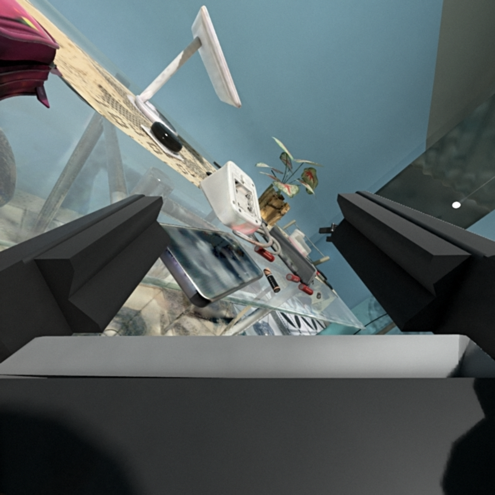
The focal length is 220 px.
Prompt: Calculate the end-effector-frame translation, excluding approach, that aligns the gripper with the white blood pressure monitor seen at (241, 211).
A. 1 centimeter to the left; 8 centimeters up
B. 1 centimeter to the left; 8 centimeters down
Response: B

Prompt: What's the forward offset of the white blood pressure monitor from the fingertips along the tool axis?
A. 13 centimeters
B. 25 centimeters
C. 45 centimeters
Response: B

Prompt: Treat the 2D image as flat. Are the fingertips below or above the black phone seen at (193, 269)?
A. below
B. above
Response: B

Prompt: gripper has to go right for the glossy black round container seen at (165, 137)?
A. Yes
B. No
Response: B

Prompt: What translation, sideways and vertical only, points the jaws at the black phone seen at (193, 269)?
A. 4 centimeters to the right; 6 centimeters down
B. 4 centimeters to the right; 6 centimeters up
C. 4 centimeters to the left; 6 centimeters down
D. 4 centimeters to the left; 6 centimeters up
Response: C

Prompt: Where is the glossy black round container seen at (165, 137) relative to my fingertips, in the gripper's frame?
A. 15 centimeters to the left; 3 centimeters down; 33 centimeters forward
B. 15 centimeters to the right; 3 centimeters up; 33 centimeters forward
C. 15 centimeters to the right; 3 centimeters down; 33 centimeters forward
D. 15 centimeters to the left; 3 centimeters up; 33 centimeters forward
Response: D

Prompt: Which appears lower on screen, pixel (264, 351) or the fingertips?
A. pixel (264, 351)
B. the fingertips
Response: A

